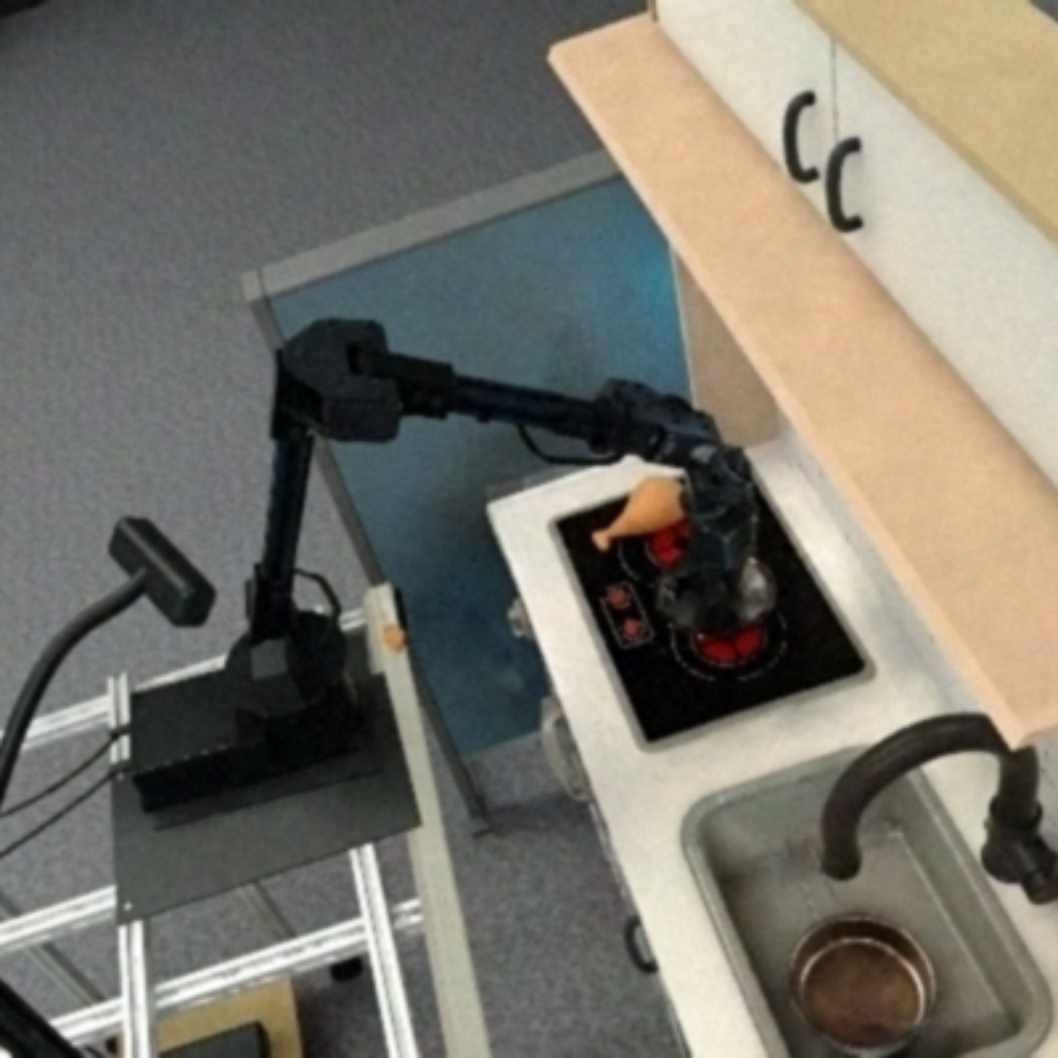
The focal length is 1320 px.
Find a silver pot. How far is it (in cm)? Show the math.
Location: (871, 958)
Endpoints: (793, 1003), (873, 915)
Size in the image = √((873 − 793)² + (1003 − 915)²) = 119 px
Real size ≈ 8.6 cm
Depth = focal length × real size ÷ size in the image = 1320 × 8.6 ÷ 119 = 95.4 cm
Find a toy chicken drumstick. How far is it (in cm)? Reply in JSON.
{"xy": [654, 509], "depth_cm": 115.5}
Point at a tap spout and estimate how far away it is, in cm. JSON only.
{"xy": [908, 741], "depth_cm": 77.0}
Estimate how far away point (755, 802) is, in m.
0.986
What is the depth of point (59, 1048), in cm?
82.8
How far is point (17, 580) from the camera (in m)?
2.364
